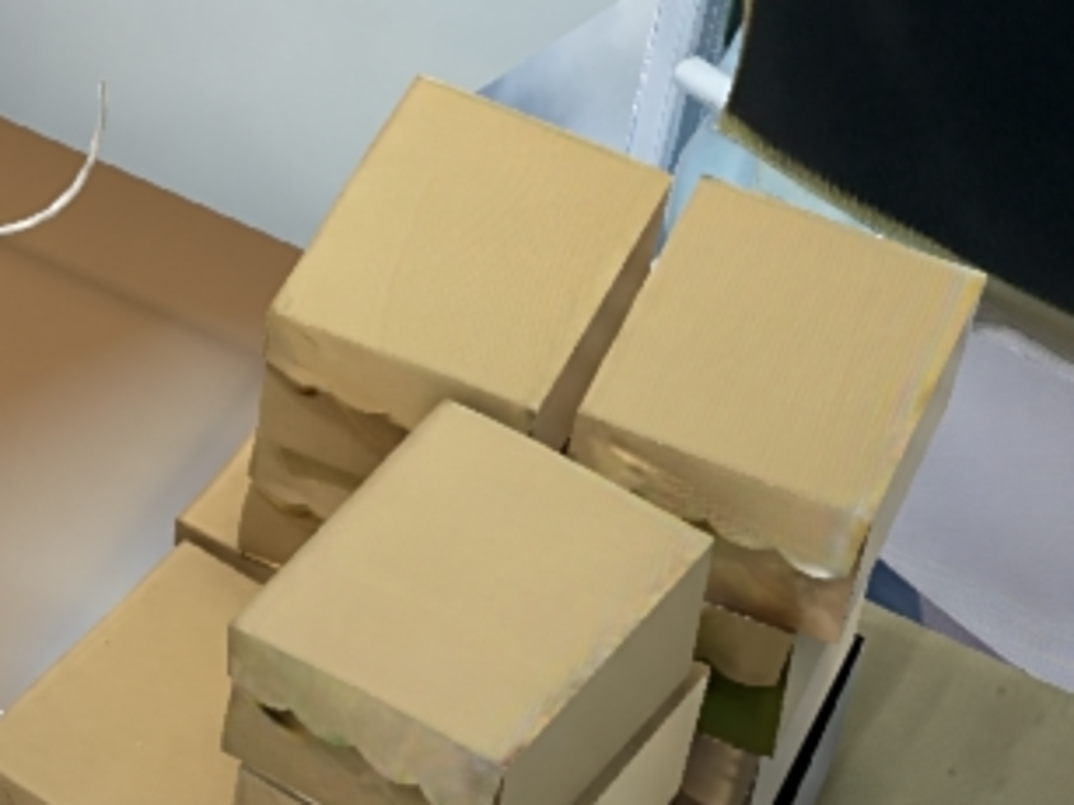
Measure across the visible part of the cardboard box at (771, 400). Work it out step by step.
Physical span ≈ 12.2 cm
Opposite edges: (619, 331), (918, 468)
Span in the image = √((918 − 619)² + (468 − 331)²) = 329 px
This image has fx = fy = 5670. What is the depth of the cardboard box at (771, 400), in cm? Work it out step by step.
Depth = focal length × physical span / span in the image = 5670 × 12.2 / 329 = 210.3 cm
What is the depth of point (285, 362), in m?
2.089
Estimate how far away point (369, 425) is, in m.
2.094
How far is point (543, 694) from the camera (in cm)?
196.2
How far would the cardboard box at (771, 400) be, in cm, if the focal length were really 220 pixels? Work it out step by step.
Depth = focal length × physical span / span in the image = 220 × 12.2 / 329 = 8.2 cm
